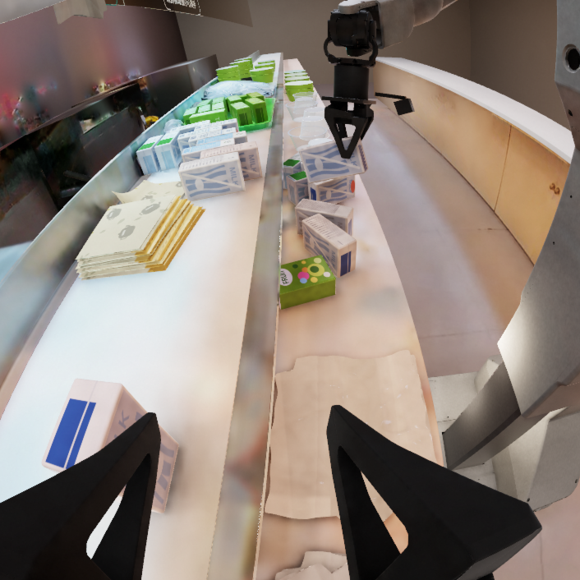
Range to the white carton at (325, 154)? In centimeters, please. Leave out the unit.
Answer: 51.2
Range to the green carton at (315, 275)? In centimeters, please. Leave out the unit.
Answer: 49.7
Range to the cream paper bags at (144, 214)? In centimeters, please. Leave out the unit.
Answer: 45.1
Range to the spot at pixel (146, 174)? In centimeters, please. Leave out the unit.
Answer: 67.0
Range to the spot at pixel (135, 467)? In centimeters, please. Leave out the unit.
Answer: 7.5
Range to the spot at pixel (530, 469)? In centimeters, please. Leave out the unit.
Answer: 56.5
